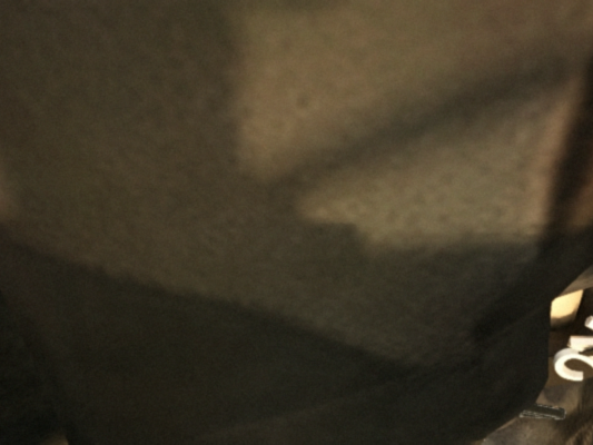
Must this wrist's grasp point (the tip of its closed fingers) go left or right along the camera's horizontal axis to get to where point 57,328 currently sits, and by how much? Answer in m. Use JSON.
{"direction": "left", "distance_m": 0.034}

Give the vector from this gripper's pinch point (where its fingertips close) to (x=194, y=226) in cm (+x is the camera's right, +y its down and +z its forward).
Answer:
(-1.1, -0.8, -2.5)

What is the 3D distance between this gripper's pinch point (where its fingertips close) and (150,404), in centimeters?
3.0

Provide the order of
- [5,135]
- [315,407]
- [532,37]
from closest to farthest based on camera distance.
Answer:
1. [532,37]
2. [5,135]
3. [315,407]

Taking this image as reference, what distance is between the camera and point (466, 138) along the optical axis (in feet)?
0.235

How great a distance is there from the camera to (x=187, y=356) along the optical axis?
106 mm

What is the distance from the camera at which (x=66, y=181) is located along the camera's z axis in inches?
3.44

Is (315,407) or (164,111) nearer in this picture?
(164,111)

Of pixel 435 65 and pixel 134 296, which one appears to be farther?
pixel 134 296

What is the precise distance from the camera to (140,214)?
3.46 inches

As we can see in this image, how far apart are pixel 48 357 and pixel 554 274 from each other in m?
0.077

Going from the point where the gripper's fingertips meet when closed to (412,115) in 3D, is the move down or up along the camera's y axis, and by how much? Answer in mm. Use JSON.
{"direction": "up", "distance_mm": 19}

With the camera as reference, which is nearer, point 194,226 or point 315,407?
point 194,226

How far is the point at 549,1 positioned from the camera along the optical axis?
0.196 feet

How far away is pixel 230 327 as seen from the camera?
10.0cm

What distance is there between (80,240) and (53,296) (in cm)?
1.4

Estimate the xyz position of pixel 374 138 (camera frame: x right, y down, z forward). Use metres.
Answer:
(0.008, -0.008, 0.073)

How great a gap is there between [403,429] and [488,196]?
6.1cm

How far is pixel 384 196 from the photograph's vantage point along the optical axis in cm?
7.9

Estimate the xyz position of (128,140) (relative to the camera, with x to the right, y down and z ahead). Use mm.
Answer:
(-18, -9, 80)

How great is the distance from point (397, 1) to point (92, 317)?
6.5 cm

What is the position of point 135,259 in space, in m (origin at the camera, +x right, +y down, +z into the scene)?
(-0.021, 0.005, 0.094)

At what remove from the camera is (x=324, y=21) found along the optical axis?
6.5 cm

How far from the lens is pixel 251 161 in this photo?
0.079 metres

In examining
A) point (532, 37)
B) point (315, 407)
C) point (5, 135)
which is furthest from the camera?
point (315, 407)
